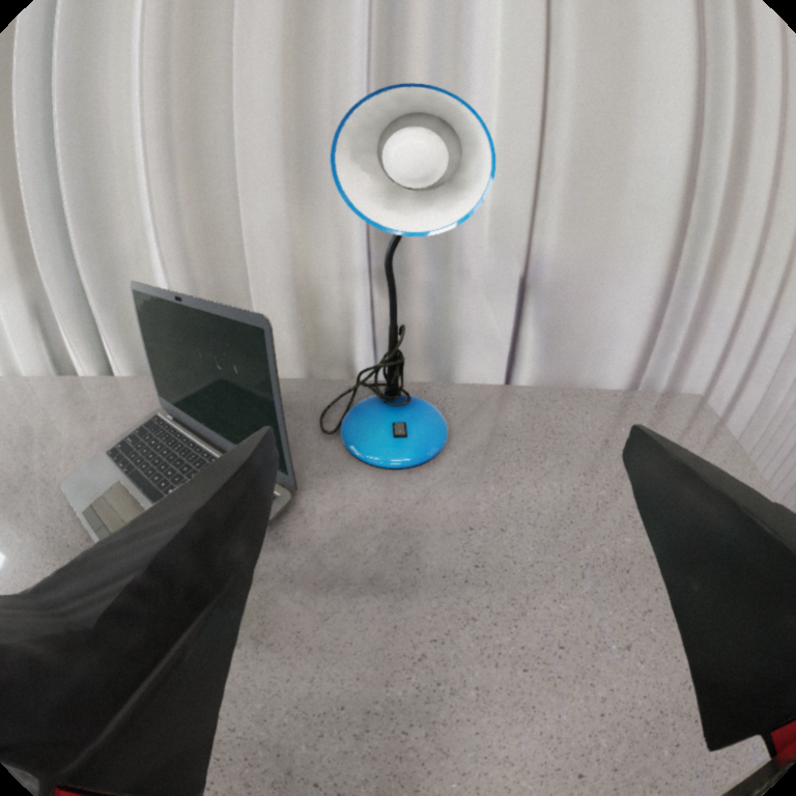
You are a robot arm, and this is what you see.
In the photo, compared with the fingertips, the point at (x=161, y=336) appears higher.
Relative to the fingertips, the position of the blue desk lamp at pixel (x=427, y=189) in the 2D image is higher.
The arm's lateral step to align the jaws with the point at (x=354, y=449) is 0.07m left.
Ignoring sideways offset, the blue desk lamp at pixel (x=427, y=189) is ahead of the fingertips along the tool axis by 0.32m.
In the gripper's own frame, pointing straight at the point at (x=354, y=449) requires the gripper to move down.
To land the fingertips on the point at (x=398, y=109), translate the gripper 0.01m left, 0.13m up and 0.29m forward.
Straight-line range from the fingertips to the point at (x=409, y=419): 0.40m.
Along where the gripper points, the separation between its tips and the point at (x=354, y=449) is 0.29m.
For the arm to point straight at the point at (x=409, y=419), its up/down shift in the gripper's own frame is 0.22m down.
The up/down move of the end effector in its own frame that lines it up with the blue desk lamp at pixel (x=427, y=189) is 0.06m up.
